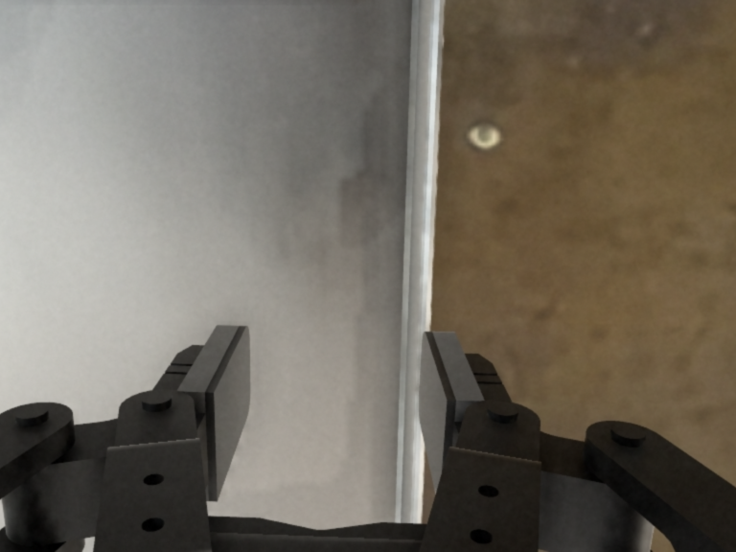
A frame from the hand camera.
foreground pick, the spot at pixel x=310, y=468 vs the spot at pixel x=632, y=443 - the spot at pixel x=632, y=443
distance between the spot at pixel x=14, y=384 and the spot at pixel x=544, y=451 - 0.156 m
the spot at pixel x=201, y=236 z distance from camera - 0.186 m
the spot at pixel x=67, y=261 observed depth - 0.187 m
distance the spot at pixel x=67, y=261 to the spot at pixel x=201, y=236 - 0.038 m
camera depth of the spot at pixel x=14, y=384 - 0.198 m
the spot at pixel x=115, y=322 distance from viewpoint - 0.192 m
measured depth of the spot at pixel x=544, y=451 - 0.114 m
